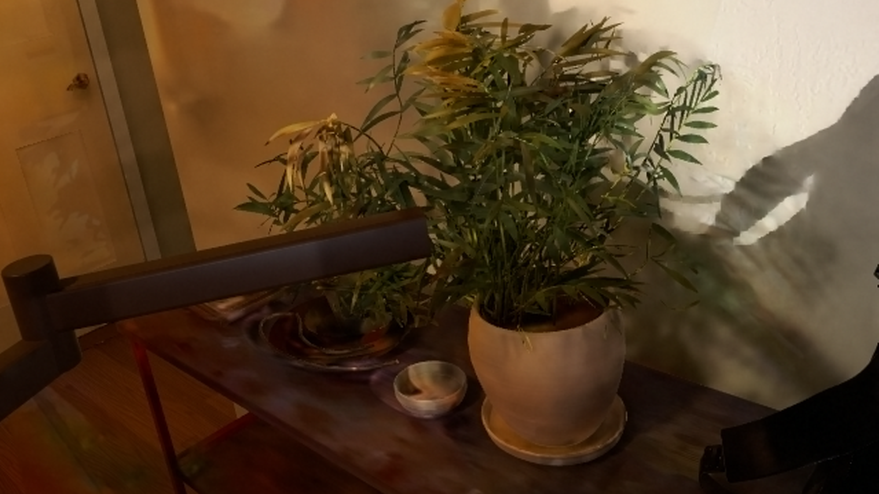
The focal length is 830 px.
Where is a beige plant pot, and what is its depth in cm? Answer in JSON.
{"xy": [550, 402], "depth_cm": 84.9}
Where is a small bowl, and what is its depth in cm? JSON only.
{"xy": [428, 380], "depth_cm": 106.6}
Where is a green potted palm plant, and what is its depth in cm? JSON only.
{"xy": [544, 292], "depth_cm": 81.0}
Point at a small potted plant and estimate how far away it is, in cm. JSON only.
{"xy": [325, 168], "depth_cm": 96.0}
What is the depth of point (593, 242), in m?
0.819
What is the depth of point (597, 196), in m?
1.020
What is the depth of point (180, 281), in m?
0.487
